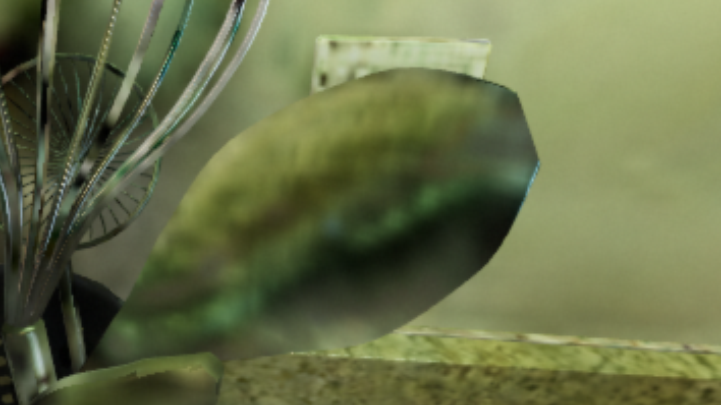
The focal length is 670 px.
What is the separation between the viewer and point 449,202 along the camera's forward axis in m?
0.146

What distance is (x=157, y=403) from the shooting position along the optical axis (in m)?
0.146

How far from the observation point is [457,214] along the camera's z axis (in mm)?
146

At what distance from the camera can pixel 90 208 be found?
0.622 feet

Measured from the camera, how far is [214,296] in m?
0.154

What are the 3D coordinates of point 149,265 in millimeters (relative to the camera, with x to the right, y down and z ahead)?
(-49, 15, 147)

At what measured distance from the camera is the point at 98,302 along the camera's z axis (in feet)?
0.766

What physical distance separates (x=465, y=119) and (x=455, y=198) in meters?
0.017

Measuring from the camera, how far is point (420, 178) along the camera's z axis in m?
0.145

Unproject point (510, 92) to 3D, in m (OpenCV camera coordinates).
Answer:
(0.026, -0.020, 0.137)

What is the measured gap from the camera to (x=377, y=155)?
0.470 ft

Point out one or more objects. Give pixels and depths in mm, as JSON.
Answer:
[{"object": "metal wire utensil", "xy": [35, 287], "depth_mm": 193}, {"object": "serving spoon", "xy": [355, 202], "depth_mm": 148}]
